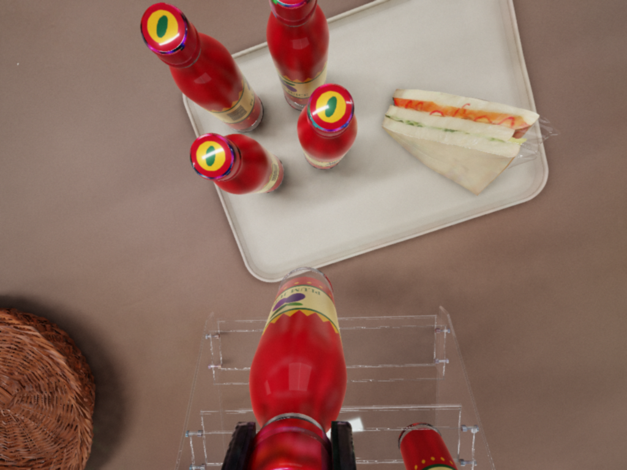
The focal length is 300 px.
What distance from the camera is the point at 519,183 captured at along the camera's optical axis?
36.2 centimetres

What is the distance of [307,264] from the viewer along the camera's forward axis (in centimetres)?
37.8

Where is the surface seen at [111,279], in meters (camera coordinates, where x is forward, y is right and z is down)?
(0.391, -0.266, 0.059)

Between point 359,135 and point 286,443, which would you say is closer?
point 286,443

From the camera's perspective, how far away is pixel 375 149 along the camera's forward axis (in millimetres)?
358

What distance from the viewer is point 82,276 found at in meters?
0.39

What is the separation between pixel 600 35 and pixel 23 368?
2.659 feet

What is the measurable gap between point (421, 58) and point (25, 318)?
58.0 centimetres

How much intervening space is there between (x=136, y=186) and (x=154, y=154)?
47 mm

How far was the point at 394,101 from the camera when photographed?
34.1 cm

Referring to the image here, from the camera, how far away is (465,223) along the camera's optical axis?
374mm

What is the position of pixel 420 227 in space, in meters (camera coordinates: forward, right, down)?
(0.368, 0.133, -0.009)

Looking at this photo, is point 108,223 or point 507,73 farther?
point 108,223

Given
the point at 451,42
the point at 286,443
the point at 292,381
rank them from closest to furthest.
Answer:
the point at 286,443 < the point at 292,381 < the point at 451,42

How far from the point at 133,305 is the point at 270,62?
354mm

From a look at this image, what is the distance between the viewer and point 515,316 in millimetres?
392

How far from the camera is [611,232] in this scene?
37.4 centimetres
